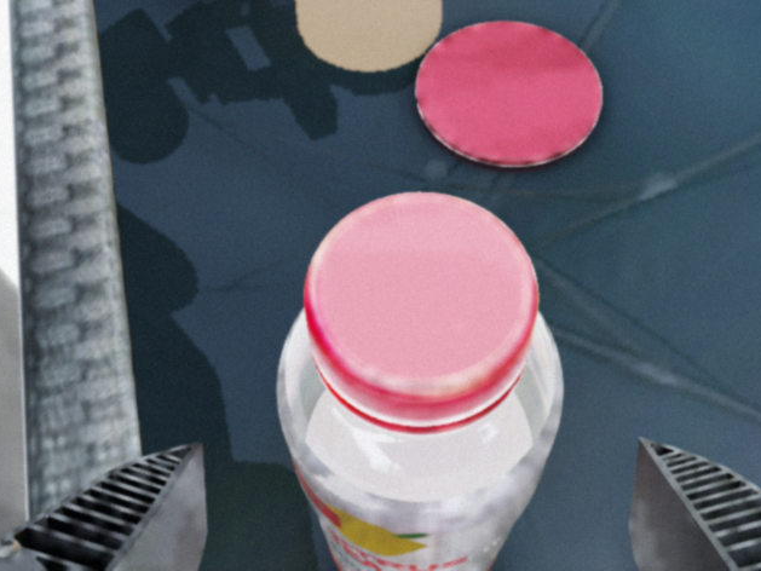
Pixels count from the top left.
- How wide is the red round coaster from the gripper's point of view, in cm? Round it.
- 9 centimetres
